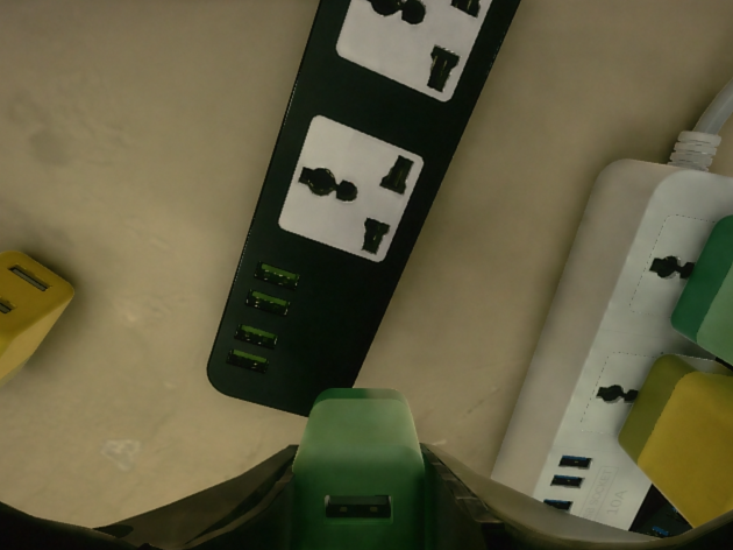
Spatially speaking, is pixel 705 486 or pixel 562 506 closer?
pixel 705 486

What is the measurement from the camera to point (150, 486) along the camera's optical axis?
19.5 cm

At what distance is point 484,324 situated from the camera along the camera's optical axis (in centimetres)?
18.0

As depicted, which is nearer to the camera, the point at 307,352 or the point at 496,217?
the point at 307,352

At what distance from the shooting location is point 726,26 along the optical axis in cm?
14.9

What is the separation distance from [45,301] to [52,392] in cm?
5.4

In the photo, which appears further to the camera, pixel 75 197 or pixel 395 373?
pixel 395 373

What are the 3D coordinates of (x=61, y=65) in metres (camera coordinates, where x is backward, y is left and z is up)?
(-0.138, 0.096, 0.066)

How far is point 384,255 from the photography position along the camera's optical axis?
0.134 meters

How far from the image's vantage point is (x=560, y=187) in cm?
16.3

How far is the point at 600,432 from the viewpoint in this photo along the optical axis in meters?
0.165

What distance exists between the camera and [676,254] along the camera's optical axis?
0.142 m

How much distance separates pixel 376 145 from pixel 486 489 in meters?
0.091

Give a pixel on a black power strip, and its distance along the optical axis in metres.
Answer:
[305,232], 0.130 metres

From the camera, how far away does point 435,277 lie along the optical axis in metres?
0.172

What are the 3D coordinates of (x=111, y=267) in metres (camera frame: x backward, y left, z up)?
(-0.160, 0.094, 0.003)

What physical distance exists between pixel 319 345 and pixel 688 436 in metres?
0.118

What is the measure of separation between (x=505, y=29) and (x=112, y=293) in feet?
0.518
